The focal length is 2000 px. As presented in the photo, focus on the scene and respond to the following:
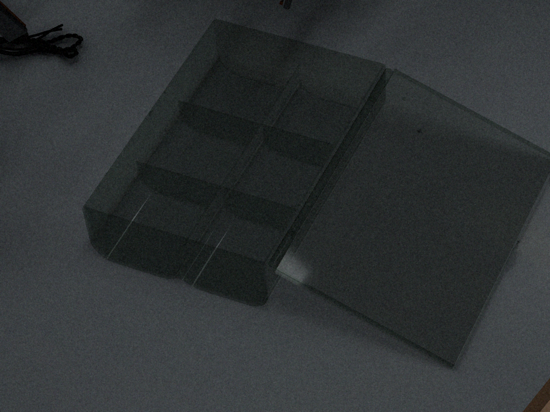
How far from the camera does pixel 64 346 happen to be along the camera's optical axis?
118.2cm

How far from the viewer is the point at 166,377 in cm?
116.1

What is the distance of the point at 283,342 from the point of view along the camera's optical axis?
1.17m

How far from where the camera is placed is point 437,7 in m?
1.36

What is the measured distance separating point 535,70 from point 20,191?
0.35 meters

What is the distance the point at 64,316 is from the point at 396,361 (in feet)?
0.66

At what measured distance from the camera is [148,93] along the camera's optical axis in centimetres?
132.5

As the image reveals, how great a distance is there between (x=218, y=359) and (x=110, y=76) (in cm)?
25.7

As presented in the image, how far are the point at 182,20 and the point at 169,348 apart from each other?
0.29m

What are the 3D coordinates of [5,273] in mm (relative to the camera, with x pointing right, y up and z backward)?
(-165, -42, -1224)

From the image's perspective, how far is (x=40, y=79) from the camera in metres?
1.34

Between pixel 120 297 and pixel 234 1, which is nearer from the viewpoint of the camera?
pixel 120 297

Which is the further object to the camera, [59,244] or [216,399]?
[59,244]

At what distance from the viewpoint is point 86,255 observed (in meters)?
1.23

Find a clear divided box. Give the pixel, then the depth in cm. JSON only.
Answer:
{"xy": [358, 146], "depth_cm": 122.2}

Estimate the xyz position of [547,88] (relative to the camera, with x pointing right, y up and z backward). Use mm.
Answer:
(178, 76, -1302)

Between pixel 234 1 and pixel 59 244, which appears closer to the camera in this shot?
pixel 59 244

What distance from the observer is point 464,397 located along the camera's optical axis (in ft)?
3.73
